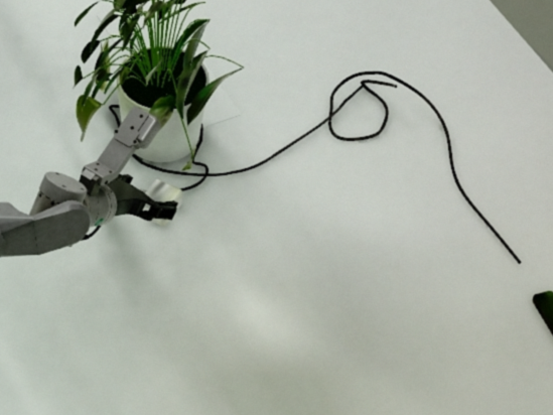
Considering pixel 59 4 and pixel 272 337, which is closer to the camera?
pixel 272 337

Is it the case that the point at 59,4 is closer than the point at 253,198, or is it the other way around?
the point at 253,198

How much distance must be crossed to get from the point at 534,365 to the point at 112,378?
0.58 metres

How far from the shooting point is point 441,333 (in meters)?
2.29

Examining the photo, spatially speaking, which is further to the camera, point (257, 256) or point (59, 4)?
point (59, 4)

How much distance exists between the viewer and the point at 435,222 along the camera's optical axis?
2417 mm

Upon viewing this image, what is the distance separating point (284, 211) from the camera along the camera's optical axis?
2.41 m

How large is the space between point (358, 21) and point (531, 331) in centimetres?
65.5

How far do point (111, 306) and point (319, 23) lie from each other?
0.67m

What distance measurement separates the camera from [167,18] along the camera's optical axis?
2350 mm

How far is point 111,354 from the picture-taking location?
87.38 inches

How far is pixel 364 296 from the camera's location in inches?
91.22

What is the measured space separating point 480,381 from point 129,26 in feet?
2.25

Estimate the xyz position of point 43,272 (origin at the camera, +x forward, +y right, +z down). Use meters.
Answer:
(2.300, -0.329, 0.092)

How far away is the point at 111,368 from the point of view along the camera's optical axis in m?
2.21

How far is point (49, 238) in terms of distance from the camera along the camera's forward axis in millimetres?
2009

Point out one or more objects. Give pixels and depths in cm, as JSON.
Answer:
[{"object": "green potted plant", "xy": [183, 80], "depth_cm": 231.6}, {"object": "dark rectangular bar", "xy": [549, 316], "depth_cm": 230.7}]

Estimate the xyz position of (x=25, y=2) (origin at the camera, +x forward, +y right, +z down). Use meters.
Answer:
(2.651, -0.409, -0.334)
